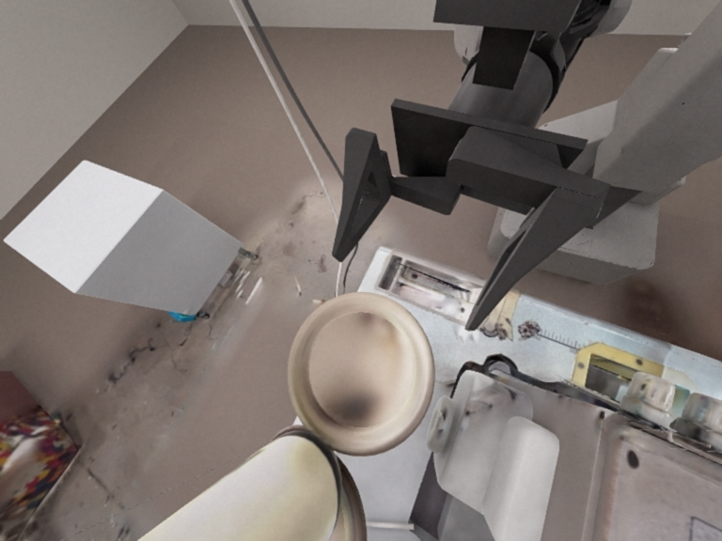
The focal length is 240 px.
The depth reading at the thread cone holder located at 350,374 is 0.21 metres.
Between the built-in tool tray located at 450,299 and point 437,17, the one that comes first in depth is point 437,17.
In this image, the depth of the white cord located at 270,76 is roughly 0.29 metres.
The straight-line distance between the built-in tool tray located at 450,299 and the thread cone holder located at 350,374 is 0.28 metres.
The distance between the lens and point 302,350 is 0.22 metres.
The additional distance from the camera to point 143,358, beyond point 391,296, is 0.93 metres.
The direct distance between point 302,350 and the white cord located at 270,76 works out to 0.32 metres.
